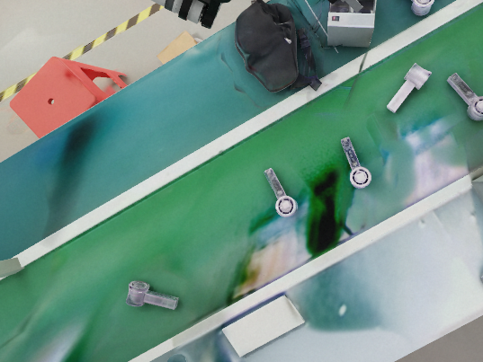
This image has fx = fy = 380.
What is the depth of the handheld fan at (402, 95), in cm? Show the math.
Real span ≈ 14.7 cm
Endpoints: (391, 111), (423, 68)
Span in the image = √((423 − 391)² + (111 − 68)²) = 54 px
Distance = focal length × real span ÷ span in the image = 380 × 14.7 ÷ 54 = 103.4 cm
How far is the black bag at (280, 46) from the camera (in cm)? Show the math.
Real span ≈ 20.5 cm
Endpoints: (242, 58), (307, 38)
Span in the image = √((307 − 242)² + (58 − 38)²) = 68 px
Distance = focal length × real span ÷ span in the image = 380 × 20.5 ÷ 68 = 114.6 cm
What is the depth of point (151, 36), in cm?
200.0
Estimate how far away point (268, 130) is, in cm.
115.2
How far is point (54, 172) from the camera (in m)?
1.215
